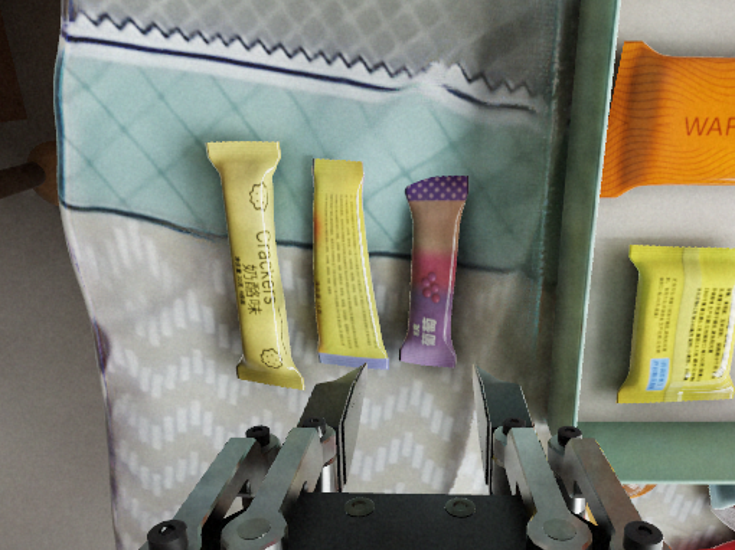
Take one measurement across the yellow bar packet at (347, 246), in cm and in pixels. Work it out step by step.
Actual size ≈ 10.7 cm
Endpoints: (343, 160), (353, 366)
Size in the image = √((353 − 343)² + (366 − 160)²) = 206 px
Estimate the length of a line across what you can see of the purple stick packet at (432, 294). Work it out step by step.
Actual size ≈ 9.7 cm
Endpoints: (431, 365), (436, 175)
Size in the image = √((436 − 431)² + (365 − 175)²) = 190 px
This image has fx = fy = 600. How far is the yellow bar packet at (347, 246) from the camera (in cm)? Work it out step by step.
Distance = focal length × actual size ÷ size in the image = 600 × 10.7 ÷ 206 = 31.2 cm
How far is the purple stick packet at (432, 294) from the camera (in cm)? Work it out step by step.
Distance = focal length × actual size ÷ size in the image = 600 × 9.7 ÷ 190 = 30.6 cm
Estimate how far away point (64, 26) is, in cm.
26.7
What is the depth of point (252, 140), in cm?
28.4
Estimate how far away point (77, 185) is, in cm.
29.5
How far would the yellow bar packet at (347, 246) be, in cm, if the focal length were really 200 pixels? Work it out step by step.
Distance = focal length × actual size ÷ size in the image = 200 × 10.7 ÷ 206 = 10.4 cm
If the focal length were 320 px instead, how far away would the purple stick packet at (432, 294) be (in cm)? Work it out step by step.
Distance = focal length × actual size ÷ size in the image = 320 × 9.7 ÷ 190 = 16.3 cm
